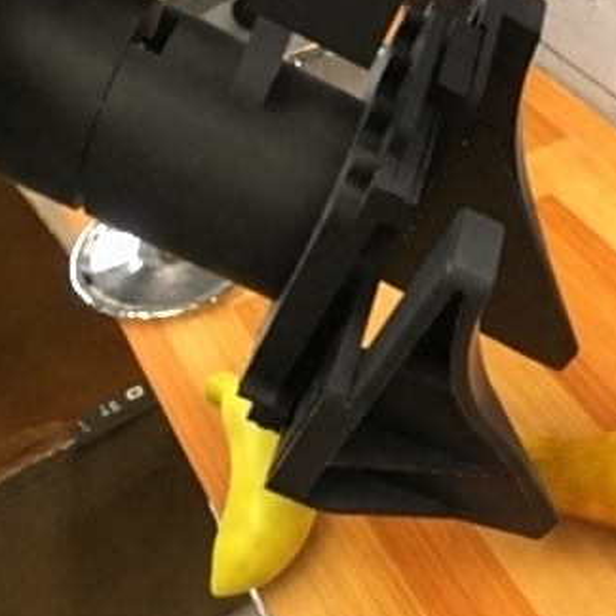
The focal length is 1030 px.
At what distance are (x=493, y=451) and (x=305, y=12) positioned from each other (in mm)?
130

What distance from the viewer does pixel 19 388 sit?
1176mm

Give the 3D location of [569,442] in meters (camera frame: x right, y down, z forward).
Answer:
(0.086, 0.044, 0.334)

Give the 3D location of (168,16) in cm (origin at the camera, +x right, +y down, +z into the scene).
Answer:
(-3.3, -6.9, 26.2)

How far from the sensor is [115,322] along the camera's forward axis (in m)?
1.196

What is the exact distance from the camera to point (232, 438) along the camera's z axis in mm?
364

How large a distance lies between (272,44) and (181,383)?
216mm

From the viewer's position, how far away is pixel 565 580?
326mm

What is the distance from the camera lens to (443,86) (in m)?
0.245

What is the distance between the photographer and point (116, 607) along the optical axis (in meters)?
0.874

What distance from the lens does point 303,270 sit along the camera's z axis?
0.808ft

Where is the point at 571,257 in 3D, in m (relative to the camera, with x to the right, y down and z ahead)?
(0.111, -0.020, 0.436)

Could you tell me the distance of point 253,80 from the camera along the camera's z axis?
0.810 ft

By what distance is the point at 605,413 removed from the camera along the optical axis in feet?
1.222
